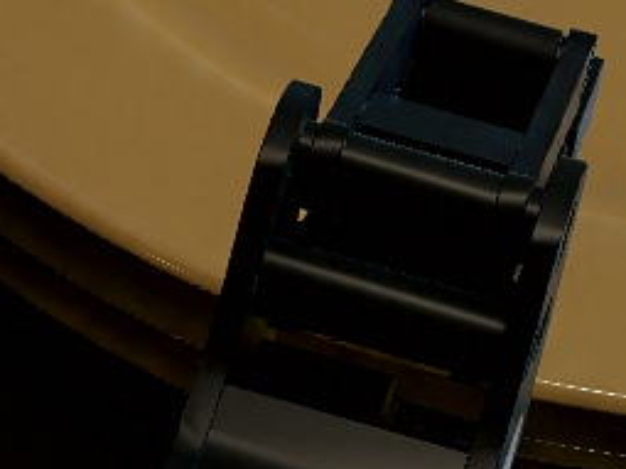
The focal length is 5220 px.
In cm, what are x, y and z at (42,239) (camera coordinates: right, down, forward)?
(-2.7, 0.0, 51.8)

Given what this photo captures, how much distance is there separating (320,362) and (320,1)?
129 millimetres

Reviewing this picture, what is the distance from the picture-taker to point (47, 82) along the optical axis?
0.522 metres

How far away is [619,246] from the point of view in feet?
1.710

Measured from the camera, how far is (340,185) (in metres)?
0.418

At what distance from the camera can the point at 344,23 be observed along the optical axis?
557 millimetres

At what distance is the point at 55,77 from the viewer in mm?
523

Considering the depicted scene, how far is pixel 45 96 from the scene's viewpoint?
0.520 metres

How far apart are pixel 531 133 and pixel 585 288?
85 mm

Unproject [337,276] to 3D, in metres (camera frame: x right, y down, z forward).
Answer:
(0.002, 0.003, 0.417)

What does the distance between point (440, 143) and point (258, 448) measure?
3.0cm

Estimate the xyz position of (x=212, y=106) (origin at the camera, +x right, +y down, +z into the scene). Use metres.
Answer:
(-0.010, -0.013, 0.527)

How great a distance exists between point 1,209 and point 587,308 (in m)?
0.059

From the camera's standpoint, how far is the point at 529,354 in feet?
1.357

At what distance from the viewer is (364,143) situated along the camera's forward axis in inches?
16.50

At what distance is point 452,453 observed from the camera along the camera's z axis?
1.356 feet
